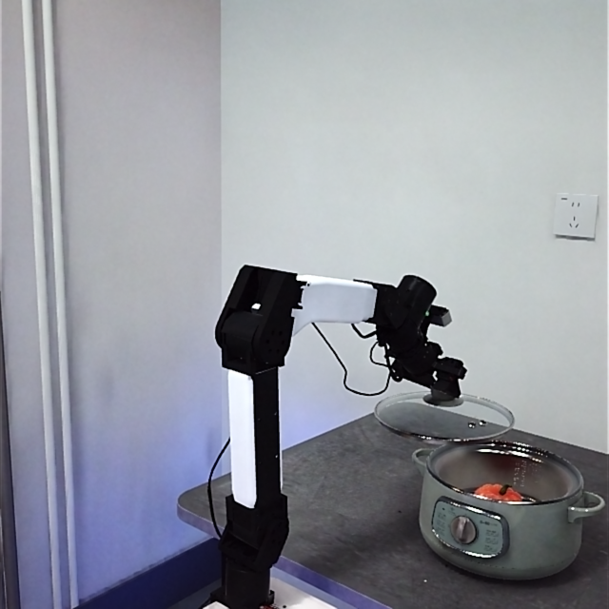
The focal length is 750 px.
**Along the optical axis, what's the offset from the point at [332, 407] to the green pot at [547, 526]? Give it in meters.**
-1.01

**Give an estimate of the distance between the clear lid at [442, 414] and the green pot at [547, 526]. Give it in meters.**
0.24

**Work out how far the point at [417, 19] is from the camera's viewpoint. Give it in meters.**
1.74

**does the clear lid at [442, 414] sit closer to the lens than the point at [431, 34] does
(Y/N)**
Y.

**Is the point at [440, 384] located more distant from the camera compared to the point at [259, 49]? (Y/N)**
N.

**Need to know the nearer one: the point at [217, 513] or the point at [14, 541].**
point at [217, 513]

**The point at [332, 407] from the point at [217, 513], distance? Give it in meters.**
0.82

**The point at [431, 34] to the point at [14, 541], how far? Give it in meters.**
1.58

